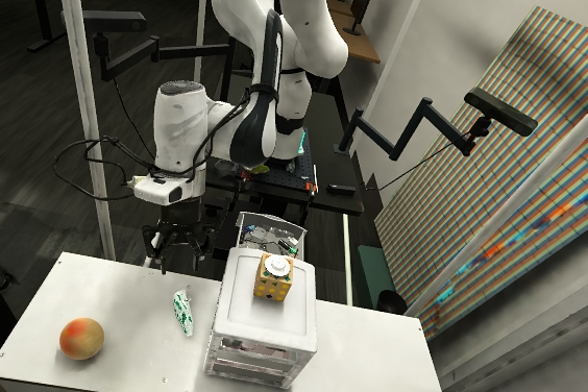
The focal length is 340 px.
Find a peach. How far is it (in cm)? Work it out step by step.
Pixel: (87, 332)
Edges: (67, 324), (96, 353)
Size in the image = √((96 - 67)² + (353 - 324)²) = 41 px
True size ≈ 7.5 cm
Distance from the camera = focal length · true size / size in the image = 340 · 7.5 / 41 = 62.2 cm
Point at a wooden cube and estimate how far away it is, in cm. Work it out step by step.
Pixel: (271, 288)
Edges: (256, 273), (291, 281)
Size in the image = √((291 - 256)² + (281 - 273)²) = 36 px
True size ≈ 6.3 cm
Distance from the camera = focal length · true size / size in the image = 340 · 6.3 / 36 = 59.5 cm
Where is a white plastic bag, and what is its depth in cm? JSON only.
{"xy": [184, 313], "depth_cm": 72.2}
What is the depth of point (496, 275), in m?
1.243
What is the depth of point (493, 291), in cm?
124.2
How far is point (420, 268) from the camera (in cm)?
165.6
